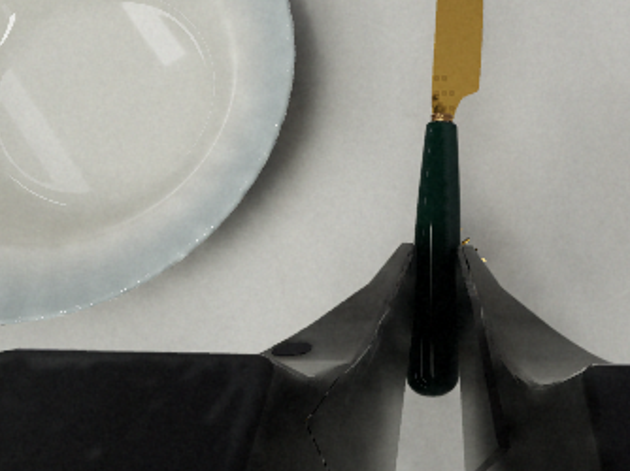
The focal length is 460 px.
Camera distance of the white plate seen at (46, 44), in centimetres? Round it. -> Estimated at 28 centimetres.
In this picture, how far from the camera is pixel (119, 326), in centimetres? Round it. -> The camera is 26 centimetres from pixel (119, 326).
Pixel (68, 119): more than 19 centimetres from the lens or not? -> yes
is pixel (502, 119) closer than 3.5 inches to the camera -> no
